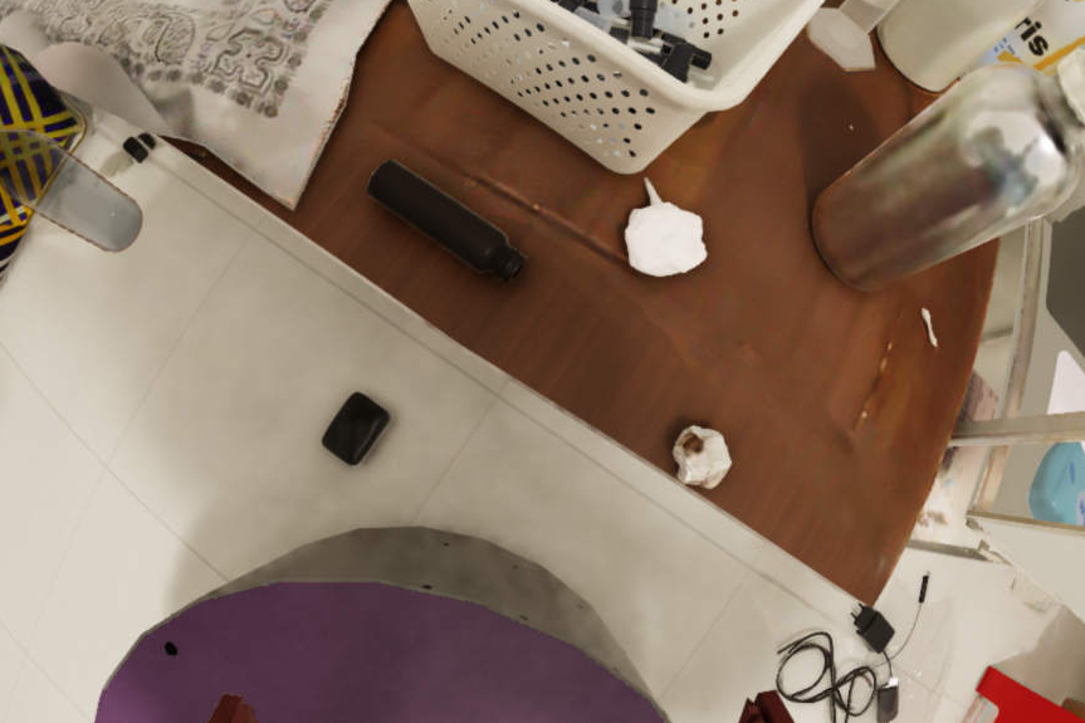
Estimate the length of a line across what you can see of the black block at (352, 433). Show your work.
True size ≈ 8.0 cm
Opposite edges: (336, 456), (375, 401)
Apparent size = √((375 - 336)² + (456 - 401)²) = 67 px
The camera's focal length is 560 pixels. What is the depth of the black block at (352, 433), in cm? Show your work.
Depth = focal length × true size / apparent size = 560 × 8.0 / 67 = 66.9 cm
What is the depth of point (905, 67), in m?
0.285
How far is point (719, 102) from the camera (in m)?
0.172
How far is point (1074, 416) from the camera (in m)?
0.185
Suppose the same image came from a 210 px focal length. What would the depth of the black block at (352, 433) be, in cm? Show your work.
Depth = focal length × true size / apparent size = 210 × 8.0 / 67 = 25.1 cm
